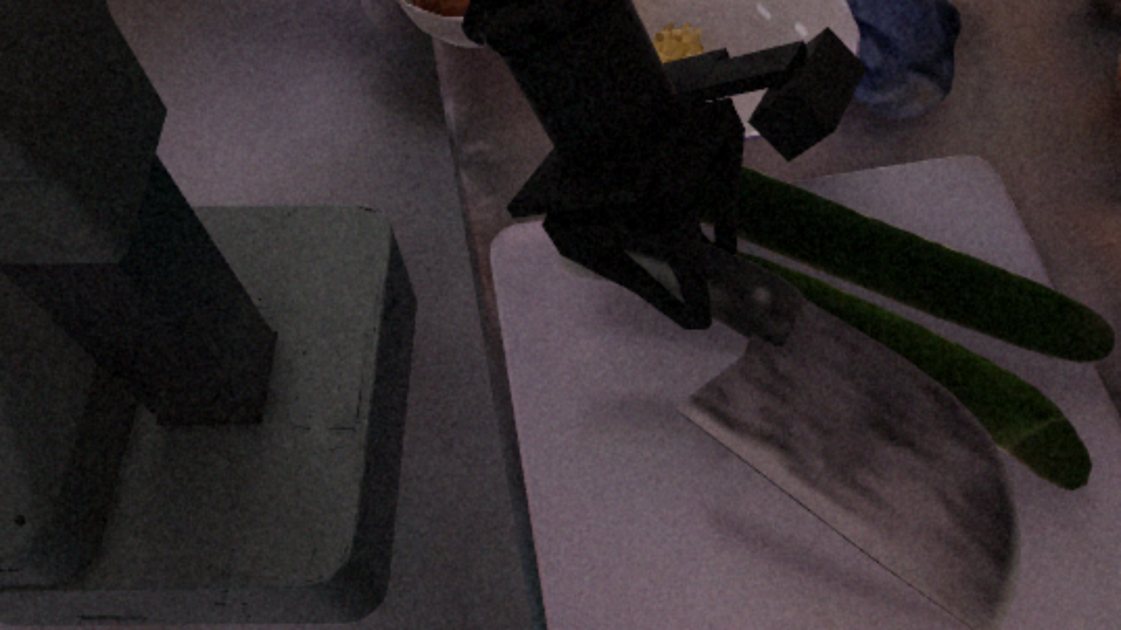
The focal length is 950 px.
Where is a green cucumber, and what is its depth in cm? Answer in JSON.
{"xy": [925, 263], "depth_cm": 52.4}
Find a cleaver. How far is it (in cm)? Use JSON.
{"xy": [800, 357], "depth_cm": 43.7}
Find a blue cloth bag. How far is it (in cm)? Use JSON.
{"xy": [890, 30], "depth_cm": 60.7}
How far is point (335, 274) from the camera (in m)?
1.198
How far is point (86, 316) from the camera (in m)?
0.873
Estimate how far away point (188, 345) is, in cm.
92.9
